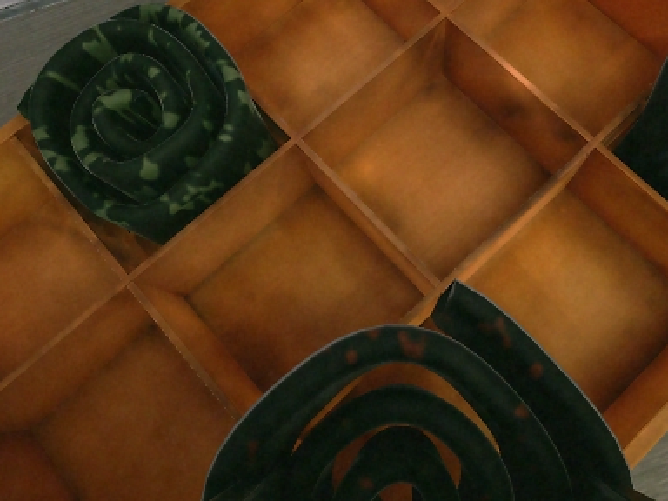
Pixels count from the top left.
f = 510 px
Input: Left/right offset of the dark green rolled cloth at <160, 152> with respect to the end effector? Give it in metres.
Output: left by 0.095
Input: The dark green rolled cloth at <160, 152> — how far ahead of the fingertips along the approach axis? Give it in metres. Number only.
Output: 0.100
